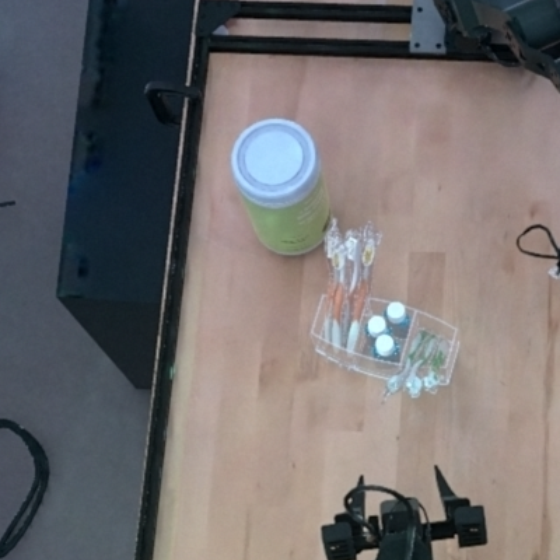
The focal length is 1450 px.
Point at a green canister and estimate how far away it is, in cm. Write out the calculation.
Location: (270, 156)
Opposite edges: (243, 200), (323, 173)
Apparent span = sqrt((323 - 243)**2 + (200 - 173)**2) = 84 px
True span ~ 10.4 cm
Depth = focal length * true span / apparent span = 1450 * 10.4 / 84 = 179.5 cm
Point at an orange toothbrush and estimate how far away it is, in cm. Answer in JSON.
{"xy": [326, 314], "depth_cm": 184.0}
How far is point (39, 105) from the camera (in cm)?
295.8
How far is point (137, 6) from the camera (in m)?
2.379
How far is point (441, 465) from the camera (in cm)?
184.9
